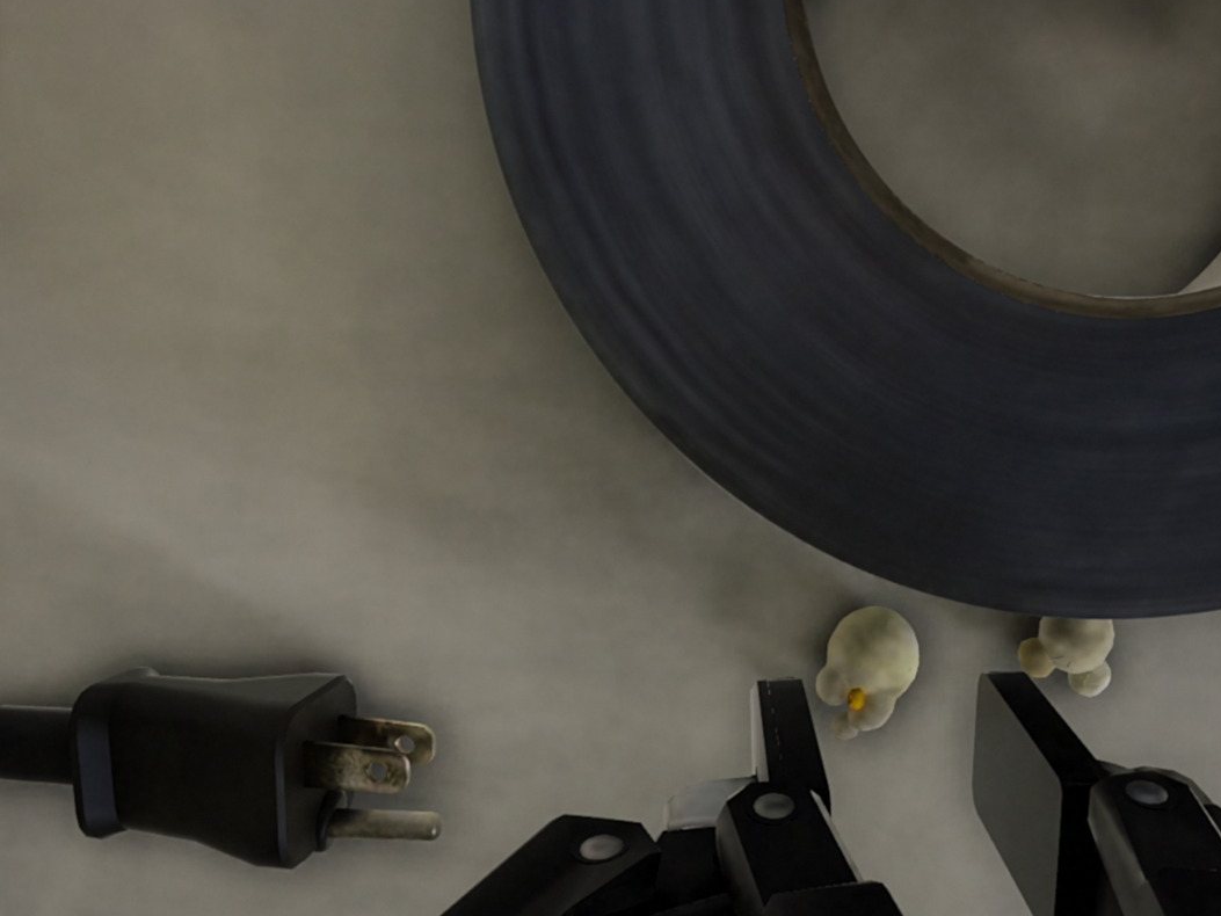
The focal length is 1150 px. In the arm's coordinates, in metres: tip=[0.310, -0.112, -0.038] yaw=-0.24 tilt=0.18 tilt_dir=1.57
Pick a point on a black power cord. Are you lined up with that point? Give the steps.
Black power cord: at (201, 780)
Going straight down, the gripper lands at: (869, 710)
Gap right in the image ≈ -0.103 m
Gap up in the image ≈ -0.006 m
Image right, in the arm's axes = (cos(yaw), sin(yaw)) = (cos(-0.24), sin(-0.24)) = (0.971, -0.238)
Image up, in the arm's axes = (-sin(yaw), cos(yaw)) = (0.238, 0.971)
Move = gap right · image right + gap up · image up = -0.103 · (0.971, -0.238) + (-0.006) · (0.238, 0.971) = (-0.101, 0.019) m
Target = tip + move = (0.310, -0.112) + (-0.101, 0.019) = (0.209, -0.093) m
Length of the move = √((-0.101)² + 0.019²) = 0.103 m
Lined up (within 0.02 m)? 0.103 ≥ 0.02, so no
